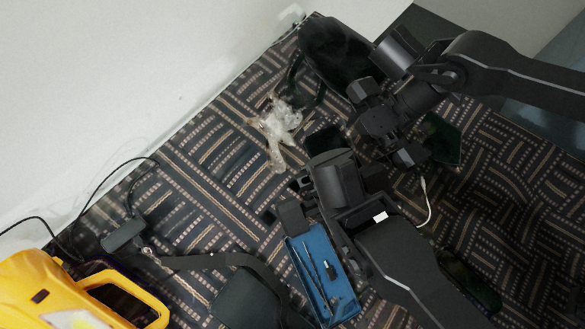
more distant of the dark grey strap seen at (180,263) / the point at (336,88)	the point at (336,88)
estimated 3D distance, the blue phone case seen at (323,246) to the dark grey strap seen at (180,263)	25 centimetres
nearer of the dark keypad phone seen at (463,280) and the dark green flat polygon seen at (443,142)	the dark keypad phone
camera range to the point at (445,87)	40 centimetres
